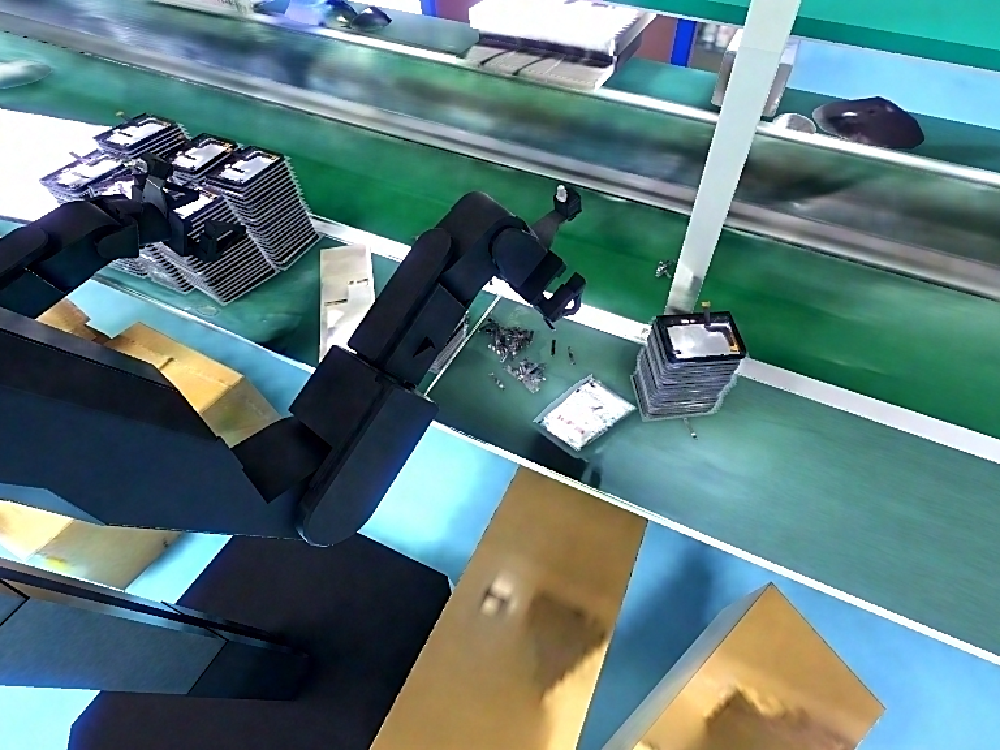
Edge to edge, how wide is the white plastic bag @ (x=594, y=401), in m? Tell me briefly.
Approximately 0.134 m.
Is it the upright post @ (x=724, y=155) or the white plastic bag @ (x=594, y=401) that's closer to the camera? Tell me briefly.
I'd say the upright post.
